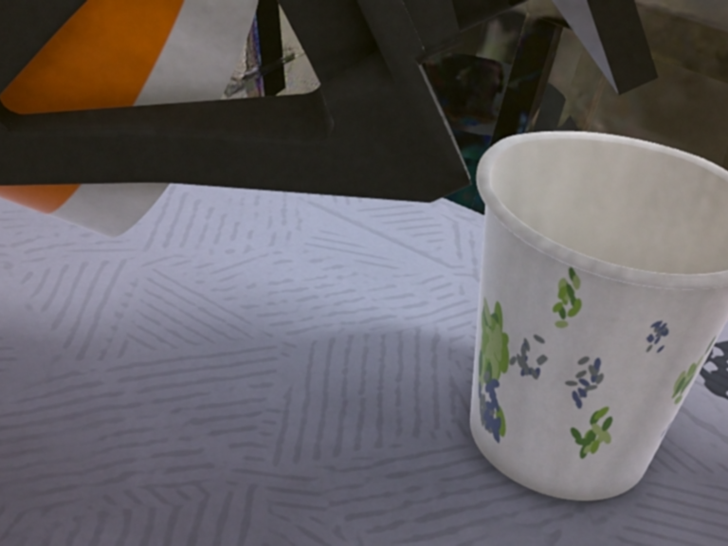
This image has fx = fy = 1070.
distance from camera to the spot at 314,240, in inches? Approximately 14.9 inches.
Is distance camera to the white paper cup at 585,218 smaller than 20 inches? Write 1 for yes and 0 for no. 1
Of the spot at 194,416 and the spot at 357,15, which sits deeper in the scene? The spot at 194,416.
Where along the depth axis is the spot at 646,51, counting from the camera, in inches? Approximately 5.7 inches.
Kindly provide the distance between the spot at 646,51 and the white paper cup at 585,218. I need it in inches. Approximately 6.3 inches.
